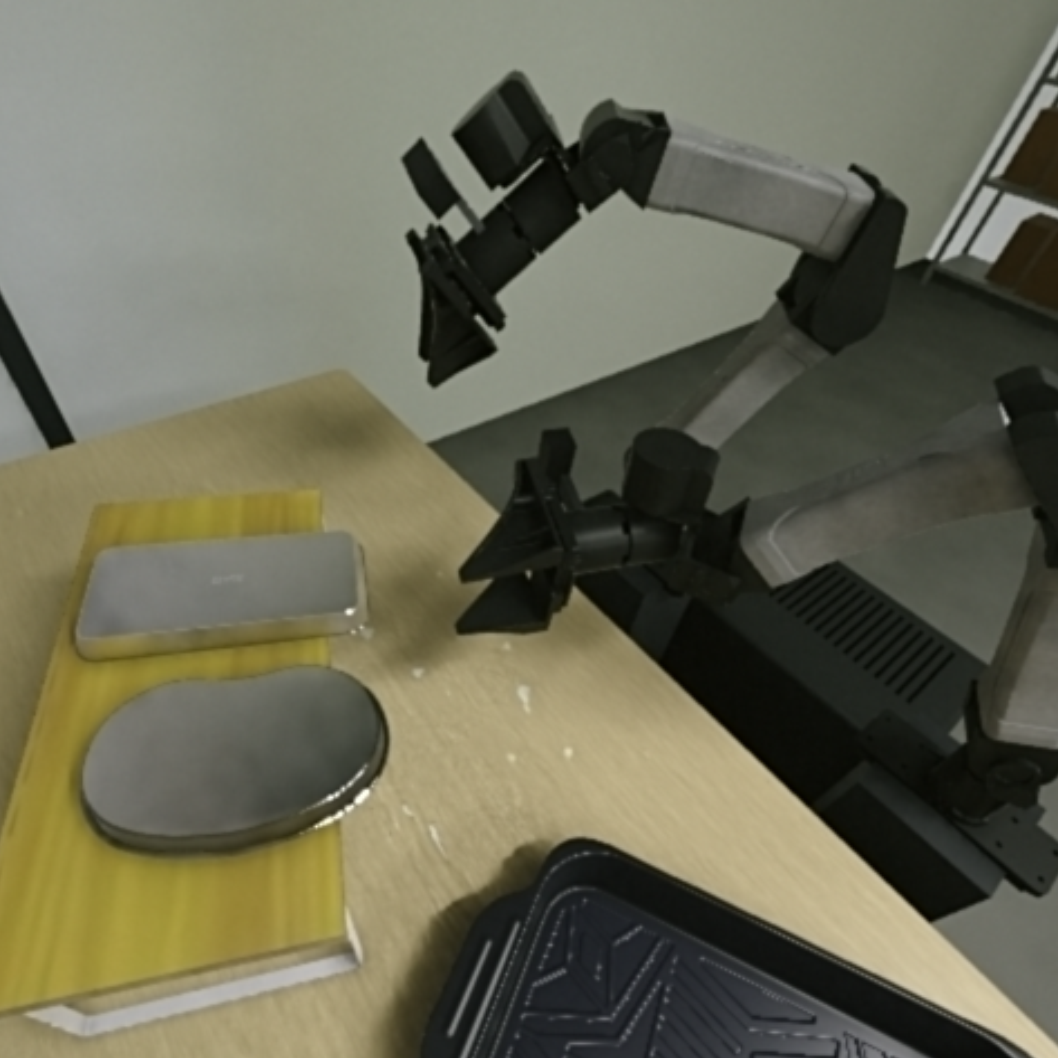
The range from the camera to the silver kidney-shaped tray at (314, 770) is 40.5 cm.
A grasp on the silver kidney-shaped tray at (314, 770) requires a jaw opening of about 11.9 cm.
Measured in 3D, the distance from the silver kidney-shaped tray at (314, 770) to the wooden stand at (43, 947) is 16.6 cm.
The depth at the wooden stand at (43, 947) is 34.6 cm.
